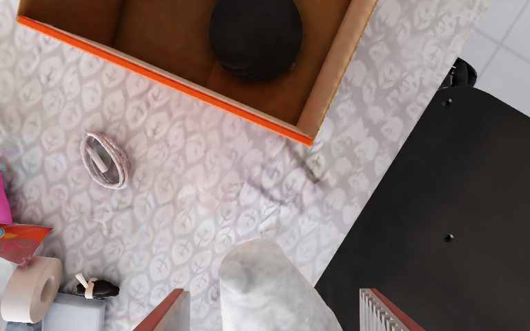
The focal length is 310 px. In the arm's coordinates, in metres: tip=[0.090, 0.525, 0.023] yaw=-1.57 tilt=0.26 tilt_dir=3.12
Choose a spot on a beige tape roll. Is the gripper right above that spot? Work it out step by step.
Beige tape roll: at (27, 285)
Where the gripper would land: (273, 271)
Offset right in the image ≈ -0.215 m
Offset up in the image ≈ -0.076 m
Image right, in the arm's axes = (cos(yaw), sin(yaw)) = (cos(-1.57), sin(-1.57)) = (0.001, -1.000)
Image up, in the arm's axes = (-sin(yaw), cos(yaw)) = (1.000, 0.001)
Move = offset right × image right + offset up × image up = -0.215 × (0.001, -1.000) + (-0.076) × (1.000, 0.001) = (-0.076, 0.215) m
Goal = tip + move = (0.090, 0.525) + (-0.076, 0.215) = (0.014, 0.740) m
Distance to move = √((-0.076)² + 0.215²) = 0.228 m
Lined up (within 0.02 m)? 0.228 ≥ 0.02, so no
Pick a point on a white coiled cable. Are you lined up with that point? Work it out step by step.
White coiled cable: at (108, 144)
Where the gripper would land: (273, 271)
Offset right in the image ≈ -0.151 m
Offset up in the image ≈ 0.044 m
Image right, in the arm's axes = (cos(yaw), sin(yaw)) = (cos(-1.57), sin(-1.57)) = (0.001, -1.000)
Image up, in the arm's axes = (-sin(yaw), cos(yaw)) = (1.000, 0.001)
Move = offset right × image right + offset up × image up = -0.151 × (0.001, -1.000) + 0.044 × (1.000, 0.001) = (0.044, 0.151) m
Goal = tip + move = (0.090, 0.525) + (0.044, 0.151) = (0.134, 0.676) m
Distance to move = √(0.044² + 0.151²) = 0.157 m
Lined up (within 0.02 m)? 0.157 ≥ 0.02, so no
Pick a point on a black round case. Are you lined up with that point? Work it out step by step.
Black round case: at (266, 29)
Where the gripper would land: (273, 271)
Offset right in the image ≈ -0.004 m
Offset up in the image ≈ 0.138 m
Image right, in the arm's axes = (cos(yaw), sin(yaw)) = (cos(-1.57), sin(-1.57)) = (0.001, -1.000)
Image up, in the arm's axes = (-sin(yaw), cos(yaw)) = (1.000, 0.001)
Move = offset right × image right + offset up × image up = -0.004 × (0.001, -1.000) + 0.138 × (1.000, 0.001) = (0.138, 0.004) m
Goal = tip + move = (0.090, 0.525) + (0.138, 0.004) = (0.228, 0.529) m
Distance to move = √(0.138² + 0.004²) = 0.138 m
Lined up (within 0.02 m)? 0.138 ≥ 0.02, so no
